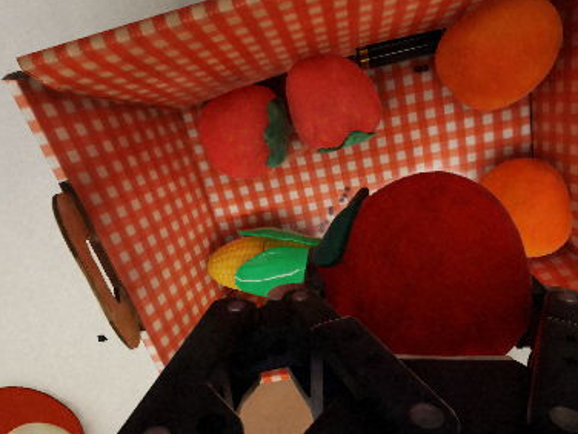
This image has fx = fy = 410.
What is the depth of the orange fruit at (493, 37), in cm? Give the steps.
Physical span ≈ 4.9 cm
Endpoints: (473, 7), (530, 92)
Apparent span = sqrt((530 - 473)^2 + (92 - 7)^2) = 102 px
Depth = focal length * physical span / apparent span = 410 * 4.9 / 102 = 19.7 cm
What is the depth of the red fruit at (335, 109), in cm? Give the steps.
Physical span ≈ 5.0 cm
Endpoints: (318, 54), (347, 147)
Apparent span = sqrt((347 - 318)^2 + (147 - 54)^2) = 97 px
Depth = focal length * physical span / apparent span = 410 * 5.0 / 97 = 21.1 cm
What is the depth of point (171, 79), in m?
0.20
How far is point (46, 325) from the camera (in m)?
0.35
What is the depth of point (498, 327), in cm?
12.0
